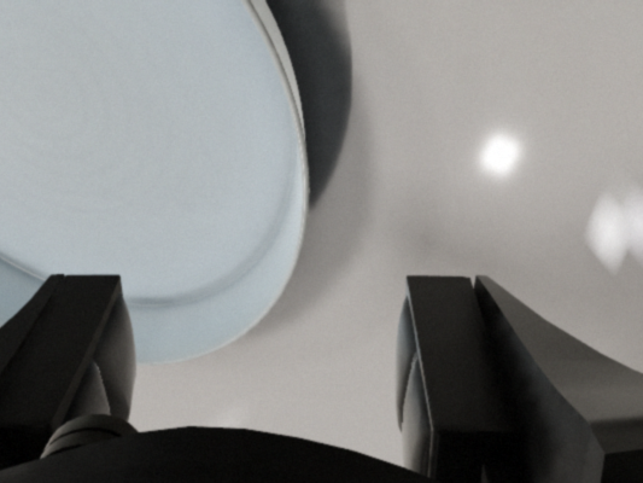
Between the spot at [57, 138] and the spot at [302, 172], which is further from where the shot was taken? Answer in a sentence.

The spot at [57, 138] is the more distant one.

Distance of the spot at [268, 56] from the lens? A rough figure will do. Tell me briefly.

Looks like 21 centimetres.

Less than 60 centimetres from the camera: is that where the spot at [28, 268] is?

Yes

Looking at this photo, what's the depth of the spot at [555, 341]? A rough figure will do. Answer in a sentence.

That's 11 centimetres.

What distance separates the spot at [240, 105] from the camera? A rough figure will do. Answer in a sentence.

The depth is 22 centimetres.

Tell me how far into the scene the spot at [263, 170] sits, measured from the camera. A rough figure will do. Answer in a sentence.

The spot at [263, 170] sits about 23 centimetres away.

